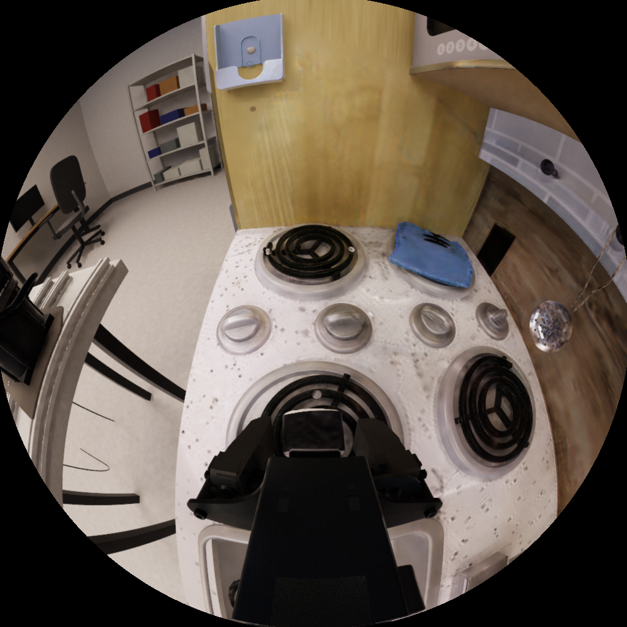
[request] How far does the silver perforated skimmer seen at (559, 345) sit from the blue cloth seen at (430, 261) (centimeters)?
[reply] 17.8 cm
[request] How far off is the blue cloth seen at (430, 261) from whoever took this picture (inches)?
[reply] 9.1 in
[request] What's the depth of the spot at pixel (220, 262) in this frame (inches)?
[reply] 46.7 in
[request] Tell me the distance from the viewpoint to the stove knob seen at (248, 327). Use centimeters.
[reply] 19.0 cm
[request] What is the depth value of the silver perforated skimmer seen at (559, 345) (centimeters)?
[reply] 11.0 cm
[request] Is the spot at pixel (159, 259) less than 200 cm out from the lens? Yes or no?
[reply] yes
